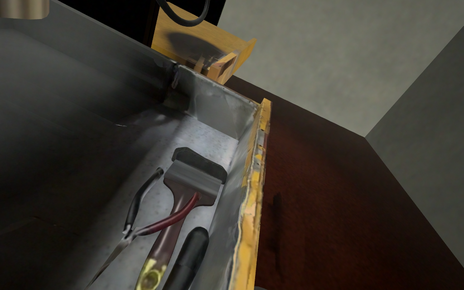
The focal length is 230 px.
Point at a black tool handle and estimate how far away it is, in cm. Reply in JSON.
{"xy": [190, 268], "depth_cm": 18.7}
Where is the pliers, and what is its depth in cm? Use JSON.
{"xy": [142, 190], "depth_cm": 23.9}
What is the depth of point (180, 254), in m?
0.196
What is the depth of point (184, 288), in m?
0.176
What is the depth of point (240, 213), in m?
0.180
